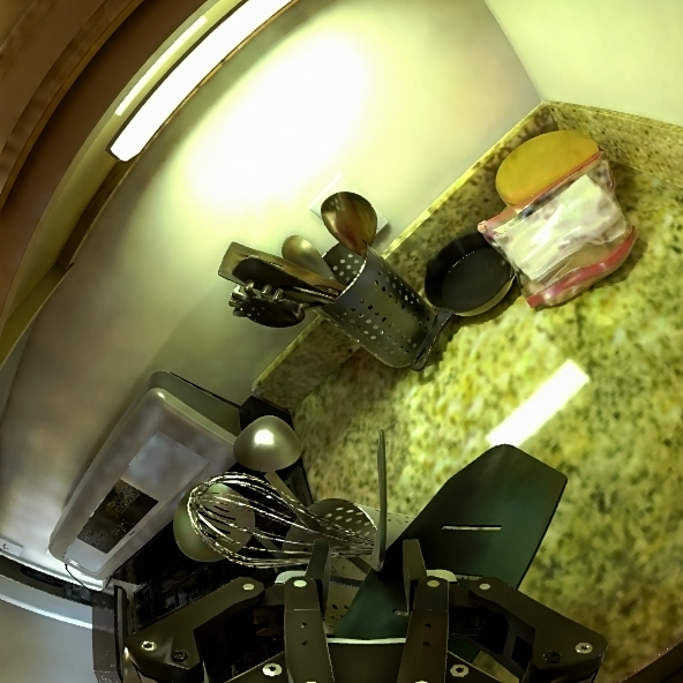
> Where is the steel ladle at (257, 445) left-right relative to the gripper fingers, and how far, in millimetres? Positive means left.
+101
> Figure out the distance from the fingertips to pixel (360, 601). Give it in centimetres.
9.2
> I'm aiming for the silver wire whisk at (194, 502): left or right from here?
left
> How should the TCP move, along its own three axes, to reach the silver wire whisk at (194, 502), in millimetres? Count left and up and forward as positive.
(+149, -29, +116)
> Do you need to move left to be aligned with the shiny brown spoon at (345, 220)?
yes
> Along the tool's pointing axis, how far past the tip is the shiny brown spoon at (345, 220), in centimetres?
29.7
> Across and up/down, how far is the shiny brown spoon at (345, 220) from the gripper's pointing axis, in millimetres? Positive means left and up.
(+31, +283)
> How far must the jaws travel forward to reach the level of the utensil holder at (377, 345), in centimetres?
36.3
